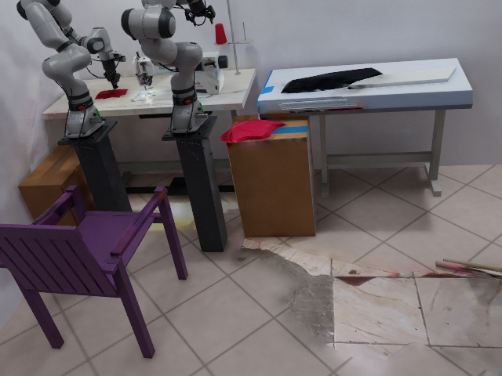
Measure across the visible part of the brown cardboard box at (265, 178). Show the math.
True span ≈ 46.9 cm
Edge pixels: (233, 181), (314, 174)
Span in pixels = √((314 - 233)² + (181 - 174)²) = 81 px
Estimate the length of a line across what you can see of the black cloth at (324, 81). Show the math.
True span ≈ 56.6 cm
Edge pixels: (283, 89), (381, 72)
Span in pixels = √((381 - 283)² + (89 - 72)²) = 99 px
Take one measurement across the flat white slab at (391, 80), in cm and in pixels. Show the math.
True span ≈ 56.3 cm
Edge pixels: (348, 85), (453, 73)
Span in pixels = √((453 - 348)² + (85 - 73)²) = 106 px
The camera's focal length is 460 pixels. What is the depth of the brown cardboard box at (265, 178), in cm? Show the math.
Depth = focal length × true span / span in pixels = 460 × 46.9 / 81 = 266.3 cm
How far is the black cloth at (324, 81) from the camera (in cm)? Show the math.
Depth = focal length × true span / span in pixels = 460 × 56.6 / 99 = 263.0 cm
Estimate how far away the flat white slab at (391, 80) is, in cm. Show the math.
Depth = focal length × true span / span in pixels = 460 × 56.3 / 106 = 244.3 cm
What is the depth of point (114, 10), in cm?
290.1
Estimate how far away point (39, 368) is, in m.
2.163
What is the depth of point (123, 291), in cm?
189.6
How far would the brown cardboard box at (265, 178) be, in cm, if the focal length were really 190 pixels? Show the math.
Depth = focal length × true span / span in pixels = 190 × 46.9 / 81 = 110.0 cm
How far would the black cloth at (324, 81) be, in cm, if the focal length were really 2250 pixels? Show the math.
Depth = focal length × true span / span in pixels = 2250 × 56.6 / 99 = 1286.4 cm
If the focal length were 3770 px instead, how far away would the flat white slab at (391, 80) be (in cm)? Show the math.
Depth = focal length × true span / span in pixels = 3770 × 56.3 / 106 = 2002.4 cm
